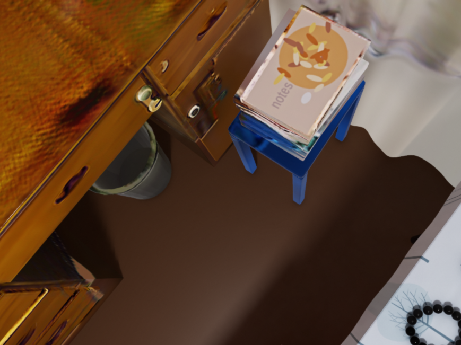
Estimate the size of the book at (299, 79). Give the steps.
Actual size ≈ 25.1 cm
Endpoints: (273, 121), (335, 22)
Size in the image = sqrt((335 - 273)^2 + (121 - 22)^2) = 117 px
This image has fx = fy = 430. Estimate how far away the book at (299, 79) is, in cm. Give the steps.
Depth = focal length * actual size / size in the image = 430 * 25.1 / 117 = 92.2 cm
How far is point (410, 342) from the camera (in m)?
0.68
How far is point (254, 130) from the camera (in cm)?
106.1
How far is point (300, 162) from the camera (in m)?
1.05
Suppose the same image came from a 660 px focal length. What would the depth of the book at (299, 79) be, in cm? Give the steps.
Depth = focal length * actual size / size in the image = 660 * 25.1 / 117 = 141.6 cm
